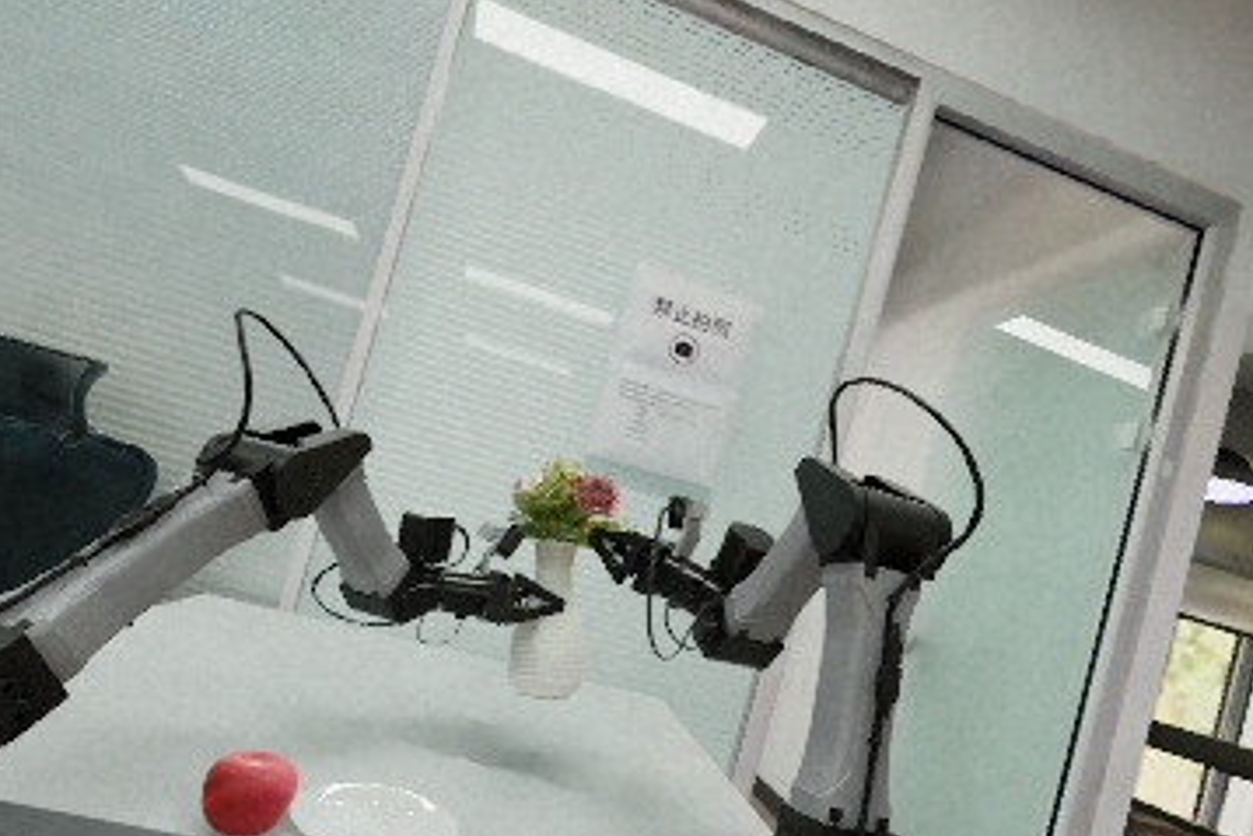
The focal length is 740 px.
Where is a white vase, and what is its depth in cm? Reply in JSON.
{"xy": [554, 662], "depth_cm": 92.8}
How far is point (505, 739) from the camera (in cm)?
107.9
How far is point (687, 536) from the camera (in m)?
0.893
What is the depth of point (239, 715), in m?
0.901
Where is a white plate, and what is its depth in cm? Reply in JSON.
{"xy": [418, 820], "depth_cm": 73.1}
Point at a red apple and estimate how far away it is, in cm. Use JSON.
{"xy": [246, 809], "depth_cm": 60.6}
